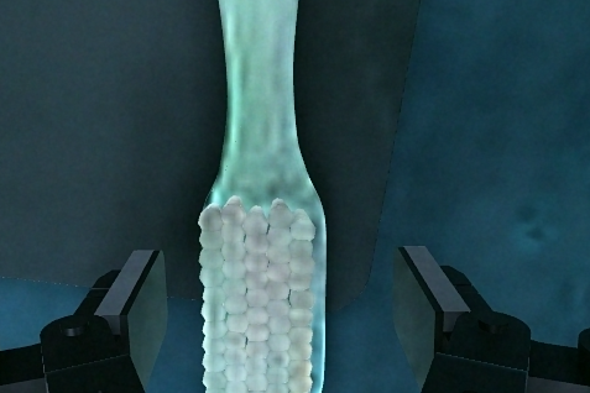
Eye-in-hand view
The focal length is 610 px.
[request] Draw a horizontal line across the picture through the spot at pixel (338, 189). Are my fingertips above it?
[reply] No.
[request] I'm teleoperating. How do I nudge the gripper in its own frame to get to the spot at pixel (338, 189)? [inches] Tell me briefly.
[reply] You'd move 0.7 in right, 0.7 in up and 1.2 in forward.
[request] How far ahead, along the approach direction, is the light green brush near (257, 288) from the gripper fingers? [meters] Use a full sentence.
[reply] The along-axis distance from the fingertips to the light green brush near (257, 288) works out to 0.008 m.
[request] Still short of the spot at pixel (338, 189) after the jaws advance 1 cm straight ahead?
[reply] yes
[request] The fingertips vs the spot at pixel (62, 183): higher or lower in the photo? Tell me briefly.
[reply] The fingertips are lower in the photo.
